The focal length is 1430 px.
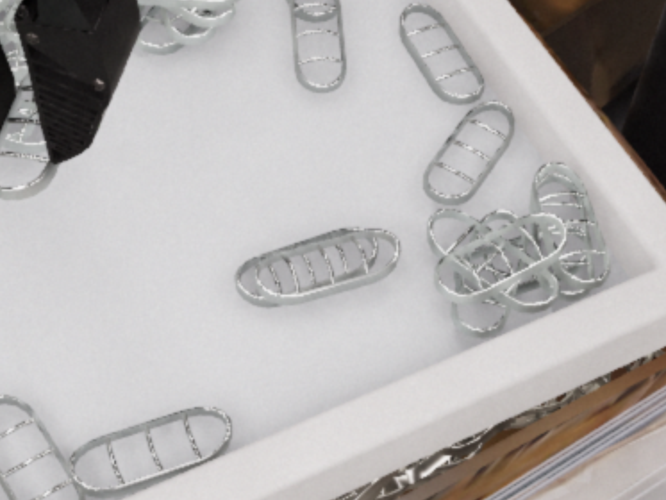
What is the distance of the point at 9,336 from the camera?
49.8 centimetres

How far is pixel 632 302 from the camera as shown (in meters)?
0.496

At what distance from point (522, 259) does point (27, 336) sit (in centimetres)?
17.6

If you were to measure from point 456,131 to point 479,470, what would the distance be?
0.134 m

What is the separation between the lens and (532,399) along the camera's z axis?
1.630 ft

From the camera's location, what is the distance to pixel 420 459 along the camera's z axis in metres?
0.511

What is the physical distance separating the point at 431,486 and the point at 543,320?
0.069m

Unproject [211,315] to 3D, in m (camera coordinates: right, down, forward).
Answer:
(-0.043, 0.023, 0.507)

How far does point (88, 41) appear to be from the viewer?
37.4 centimetres

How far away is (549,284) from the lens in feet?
1.667

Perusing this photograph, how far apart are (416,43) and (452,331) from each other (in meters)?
0.138

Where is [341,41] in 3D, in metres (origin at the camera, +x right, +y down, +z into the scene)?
(0.004, -0.084, 0.572)

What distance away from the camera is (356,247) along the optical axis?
1.729ft

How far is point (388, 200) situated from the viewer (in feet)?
1.771

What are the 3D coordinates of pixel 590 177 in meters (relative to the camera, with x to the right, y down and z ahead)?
(0.096, -0.027, 0.530)

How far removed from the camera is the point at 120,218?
0.529 m
